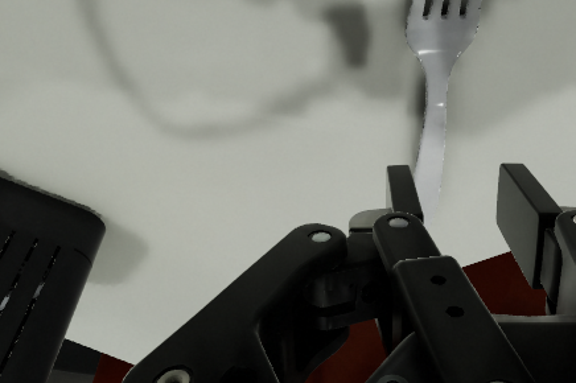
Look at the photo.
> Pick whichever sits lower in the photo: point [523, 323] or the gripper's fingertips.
point [523, 323]
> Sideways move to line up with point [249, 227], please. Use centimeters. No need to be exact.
8 to the left
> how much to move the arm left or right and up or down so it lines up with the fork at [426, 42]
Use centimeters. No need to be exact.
0 to the left, 4 up
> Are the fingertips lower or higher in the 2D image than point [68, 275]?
higher
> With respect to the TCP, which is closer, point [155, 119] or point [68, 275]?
point [155, 119]
